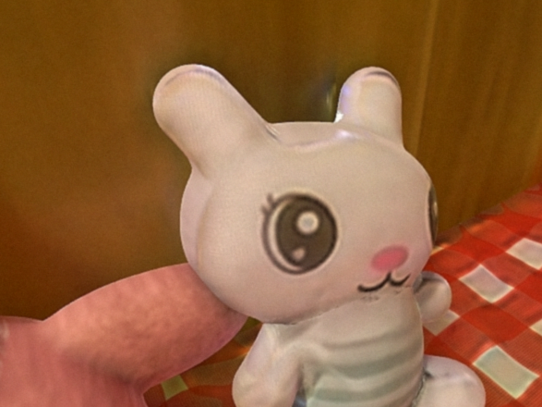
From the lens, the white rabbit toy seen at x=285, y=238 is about 14.5 cm away.
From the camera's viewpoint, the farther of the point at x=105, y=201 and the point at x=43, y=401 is the point at x=105, y=201.
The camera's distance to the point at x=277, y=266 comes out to 14.7 cm.
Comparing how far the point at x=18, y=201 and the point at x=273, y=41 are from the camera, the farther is the point at x=273, y=41.
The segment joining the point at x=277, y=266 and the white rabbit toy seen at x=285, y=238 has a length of 1.1 cm.
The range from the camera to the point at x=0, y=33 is 14.8 cm.
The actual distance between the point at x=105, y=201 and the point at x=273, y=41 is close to 10.2 cm.
